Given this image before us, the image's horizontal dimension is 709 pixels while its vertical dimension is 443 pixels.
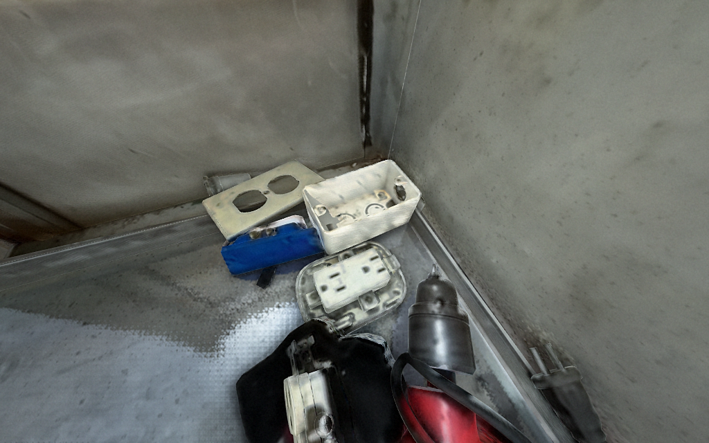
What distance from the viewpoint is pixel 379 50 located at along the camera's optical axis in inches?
8.60

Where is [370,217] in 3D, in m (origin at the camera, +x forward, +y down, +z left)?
(0.199, -0.003, -0.014)

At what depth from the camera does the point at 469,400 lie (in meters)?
0.11

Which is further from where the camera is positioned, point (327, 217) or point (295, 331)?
point (327, 217)

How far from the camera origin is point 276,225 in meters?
0.21

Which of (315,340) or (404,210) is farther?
(404,210)

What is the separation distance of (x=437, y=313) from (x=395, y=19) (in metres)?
0.25

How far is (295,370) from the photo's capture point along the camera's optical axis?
0.472 ft

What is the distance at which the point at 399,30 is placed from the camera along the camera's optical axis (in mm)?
207

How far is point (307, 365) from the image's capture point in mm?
167

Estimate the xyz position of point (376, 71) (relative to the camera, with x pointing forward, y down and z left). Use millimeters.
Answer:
(234, -158, -23)

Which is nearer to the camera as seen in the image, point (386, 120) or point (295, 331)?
point (295, 331)

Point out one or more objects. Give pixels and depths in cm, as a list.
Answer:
- white outlet (352, 282): 19.0 cm
- cream outlet (321, 410): 13.0 cm
- cream cover plate (223, 201): 22.9 cm
- white box (358, 211): 25.7 cm
- red drill (438, 333): 13.9 cm

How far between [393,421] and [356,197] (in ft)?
0.66

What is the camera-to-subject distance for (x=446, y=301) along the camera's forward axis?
15.3cm

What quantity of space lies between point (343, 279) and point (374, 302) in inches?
1.29

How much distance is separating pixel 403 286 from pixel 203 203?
216 mm

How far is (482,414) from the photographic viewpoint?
0.11 meters
